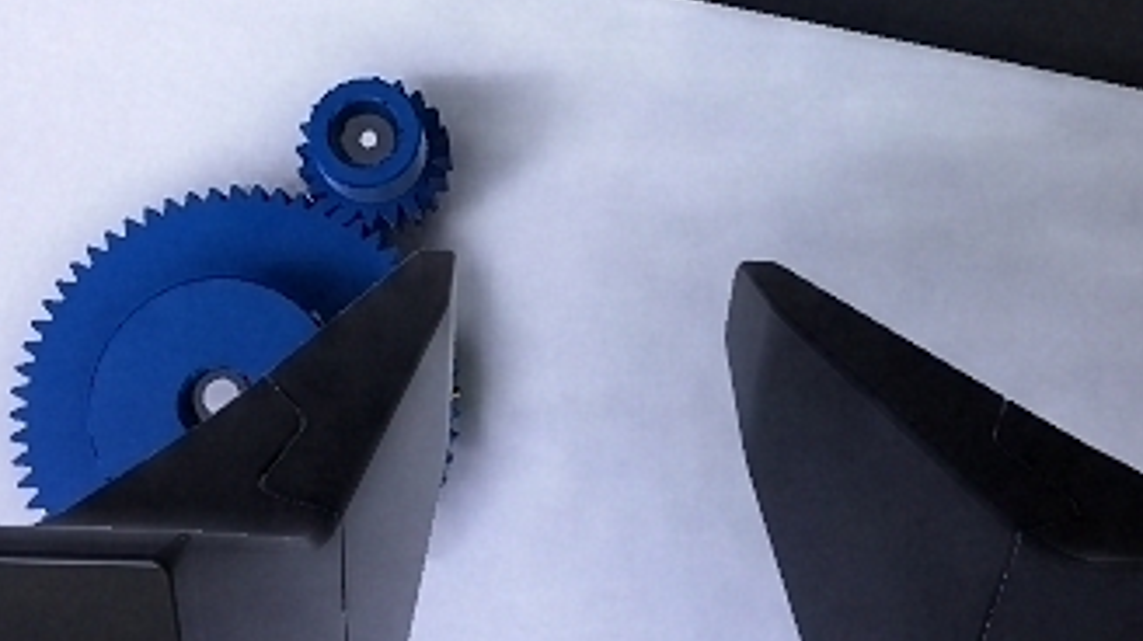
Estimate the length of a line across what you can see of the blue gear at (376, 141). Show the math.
True span ≈ 2.1 cm
Edge pixels: (366, 218), (385, 80)
Span in pixels = √((385 − 366)² + (218 − 80)²) = 139 px
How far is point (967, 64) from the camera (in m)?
0.165
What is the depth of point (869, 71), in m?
0.164
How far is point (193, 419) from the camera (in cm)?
13.6
